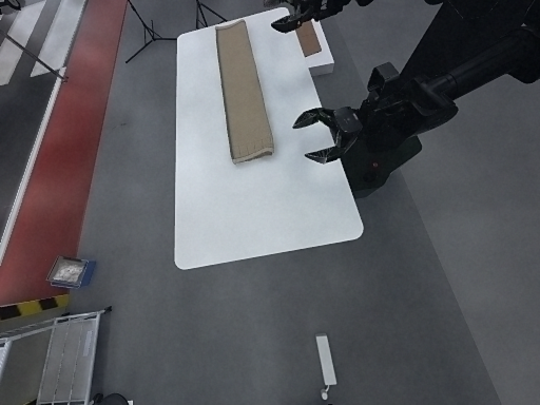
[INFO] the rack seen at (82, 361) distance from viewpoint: 115.4 centimetres.
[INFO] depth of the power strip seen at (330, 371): 99.2 centimetres.
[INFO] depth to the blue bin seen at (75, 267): 135.5 centimetres.
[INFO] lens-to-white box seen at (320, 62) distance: 162.9 centimetres.
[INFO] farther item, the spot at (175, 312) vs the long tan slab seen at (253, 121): The spot at (175, 312).
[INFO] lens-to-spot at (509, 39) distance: 35.0 centimetres.
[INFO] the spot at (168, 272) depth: 133.5 centimetres.
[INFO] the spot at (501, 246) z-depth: 108.7 centimetres.
